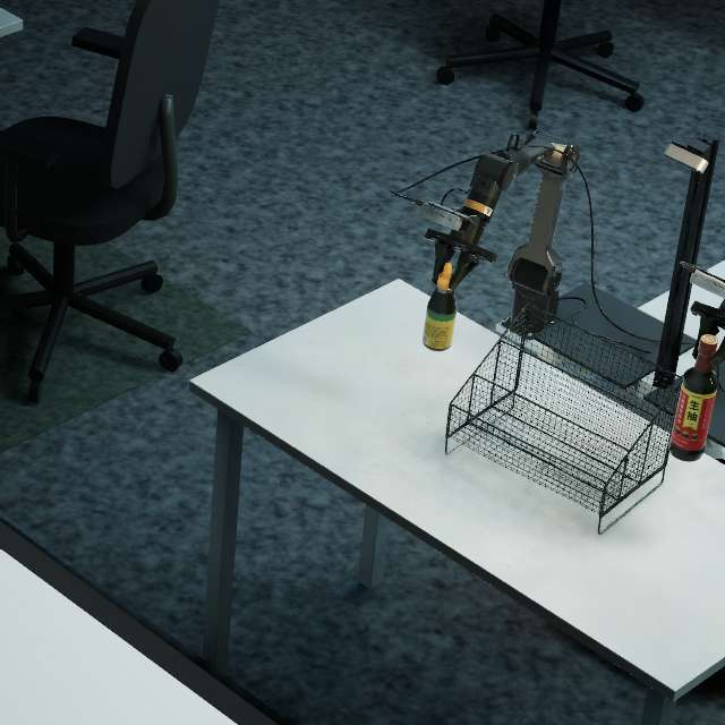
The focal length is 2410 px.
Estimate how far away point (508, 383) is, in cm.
456.4
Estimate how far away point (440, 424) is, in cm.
463.2
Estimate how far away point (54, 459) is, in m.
5.70
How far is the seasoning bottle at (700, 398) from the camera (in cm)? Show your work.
Physical size ≈ 6.2 cm
Edges: (679, 394), (714, 401)
Size in the image = √((714 − 679)² + (401 − 394)²) = 36 px
Distance = focal length × physical size / size in the image = 2410 × 6.2 / 36 = 415.1 cm
